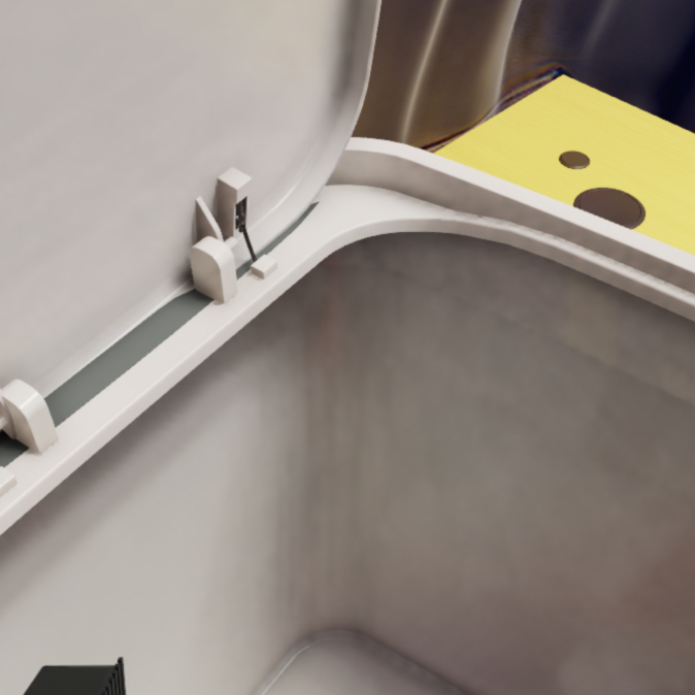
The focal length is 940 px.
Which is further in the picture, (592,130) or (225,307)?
(592,130)

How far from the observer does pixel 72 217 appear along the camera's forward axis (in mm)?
211

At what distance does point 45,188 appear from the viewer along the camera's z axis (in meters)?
0.199

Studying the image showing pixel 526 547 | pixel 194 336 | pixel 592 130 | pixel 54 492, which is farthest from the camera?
pixel 592 130

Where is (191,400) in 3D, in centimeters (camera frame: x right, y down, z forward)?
(-5.2, 1.8, 31.5)

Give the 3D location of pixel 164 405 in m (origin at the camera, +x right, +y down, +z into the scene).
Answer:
(-0.059, 0.019, 0.304)

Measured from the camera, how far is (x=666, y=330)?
0.272 metres

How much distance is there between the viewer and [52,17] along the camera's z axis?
0.584ft

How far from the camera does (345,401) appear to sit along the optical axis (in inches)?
14.64

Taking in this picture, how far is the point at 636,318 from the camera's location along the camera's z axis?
0.276m

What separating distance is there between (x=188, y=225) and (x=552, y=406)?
0.141 metres

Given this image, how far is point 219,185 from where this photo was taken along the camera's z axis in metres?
0.253

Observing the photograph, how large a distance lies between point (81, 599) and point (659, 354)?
0.200m

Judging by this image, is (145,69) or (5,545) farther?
(5,545)

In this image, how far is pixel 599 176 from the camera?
0.786m

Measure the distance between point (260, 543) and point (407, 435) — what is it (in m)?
0.083

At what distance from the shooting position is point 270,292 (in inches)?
10.36

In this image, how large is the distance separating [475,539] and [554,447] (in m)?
0.074

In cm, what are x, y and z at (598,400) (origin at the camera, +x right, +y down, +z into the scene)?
(8.2, 1.7, 30.6)

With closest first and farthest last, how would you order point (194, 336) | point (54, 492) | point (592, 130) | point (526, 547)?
point (194, 336) → point (54, 492) → point (526, 547) → point (592, 130)

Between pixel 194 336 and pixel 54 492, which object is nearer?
pixel 194 336

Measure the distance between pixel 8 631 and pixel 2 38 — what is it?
184 mm

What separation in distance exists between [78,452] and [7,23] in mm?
97
